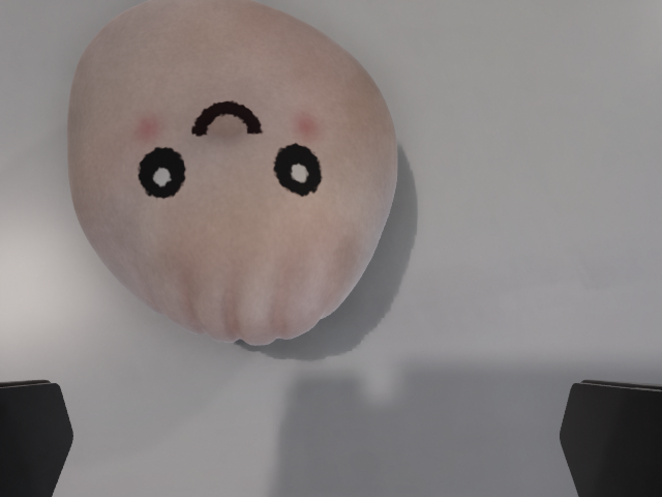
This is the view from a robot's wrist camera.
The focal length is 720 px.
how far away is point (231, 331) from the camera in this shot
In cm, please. It's about 17.2 cm away.
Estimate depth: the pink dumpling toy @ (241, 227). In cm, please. The camera is 15.9 cm from the pink dumpling toy @ (241, 227).
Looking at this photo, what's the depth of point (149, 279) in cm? Point (149, 279) sits about 16.8 cm away.
